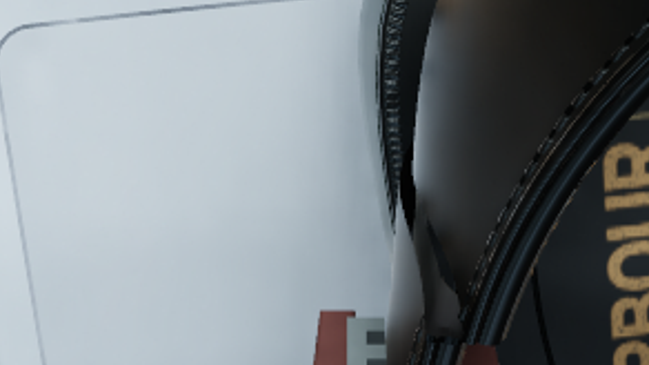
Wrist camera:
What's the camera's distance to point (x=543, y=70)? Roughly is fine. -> 0.09 m
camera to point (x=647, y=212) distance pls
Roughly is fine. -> 0.14 m
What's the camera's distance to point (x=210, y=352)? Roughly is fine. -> 0.20 m
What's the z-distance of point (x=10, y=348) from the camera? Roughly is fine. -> 0.20 m
